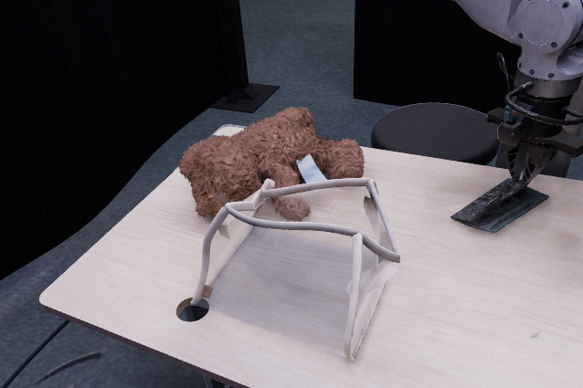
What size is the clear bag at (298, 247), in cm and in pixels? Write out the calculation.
Actual size ≈ 21.9 cm
Opposite edges: (213, 218), (387, 279)
Apparent size = √((387 - 213)² + (279 - 218)²) = 184 px
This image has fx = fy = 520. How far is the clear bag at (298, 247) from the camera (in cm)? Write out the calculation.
Depth = focal length × actual size / apparent size = 520 × 21.9 / 184 = 61.9 cm
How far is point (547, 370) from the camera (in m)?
0.617
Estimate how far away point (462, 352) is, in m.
0.649
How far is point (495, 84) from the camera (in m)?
2.222
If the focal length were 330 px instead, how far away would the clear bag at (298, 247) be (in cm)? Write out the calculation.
Depth = focal length × actual size / apparent size = 330 × 21.9 / 184 = 39.3 cm
